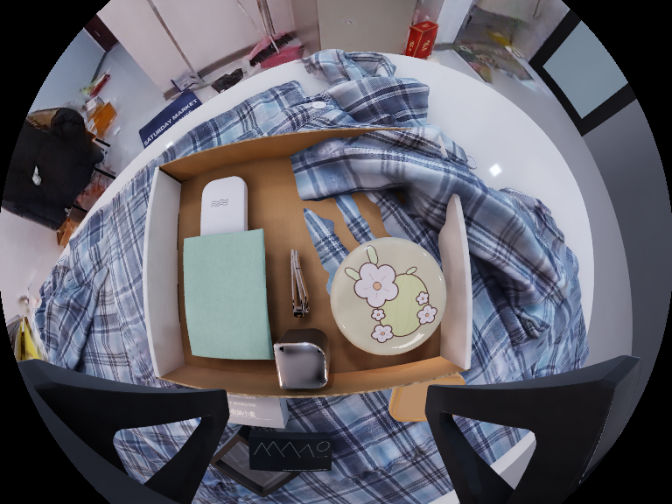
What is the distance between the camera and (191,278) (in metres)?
0.158

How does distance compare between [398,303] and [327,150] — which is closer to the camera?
[398,303]

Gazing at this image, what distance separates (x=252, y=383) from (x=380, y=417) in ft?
0.375

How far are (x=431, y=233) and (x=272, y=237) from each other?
0.130 metres

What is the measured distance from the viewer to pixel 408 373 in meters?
0.149

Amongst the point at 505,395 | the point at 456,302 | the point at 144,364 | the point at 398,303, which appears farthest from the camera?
the point at 144,364

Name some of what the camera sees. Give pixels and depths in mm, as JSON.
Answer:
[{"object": "small silver black block", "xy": [292, 361], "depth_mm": 131}, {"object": "green rectangular slab", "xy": [220, 281], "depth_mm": 158}, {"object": "black printed box", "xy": [265, 447], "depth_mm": 135}, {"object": "red container", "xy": [423, 38], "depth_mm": 877}, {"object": "dustpan", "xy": [278, 58], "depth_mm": 1012}, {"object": "chair", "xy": [87, 165], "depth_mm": 693}]

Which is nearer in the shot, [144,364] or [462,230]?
[462,230]

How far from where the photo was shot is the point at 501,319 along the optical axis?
0.570 feet

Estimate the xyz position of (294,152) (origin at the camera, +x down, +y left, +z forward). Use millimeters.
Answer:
(-85, 36, 185)

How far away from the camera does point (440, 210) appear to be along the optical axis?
162mm

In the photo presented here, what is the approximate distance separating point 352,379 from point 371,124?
0.192 meters

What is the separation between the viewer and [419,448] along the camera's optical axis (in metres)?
0.158

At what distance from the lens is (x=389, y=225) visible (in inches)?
7.21

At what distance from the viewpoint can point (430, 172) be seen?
0.139 metres

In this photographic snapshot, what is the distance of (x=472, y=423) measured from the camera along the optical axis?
162 millimetres

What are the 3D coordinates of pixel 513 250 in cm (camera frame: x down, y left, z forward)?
(-0.1, -14.3, 15.0)

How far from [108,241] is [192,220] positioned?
0.147m
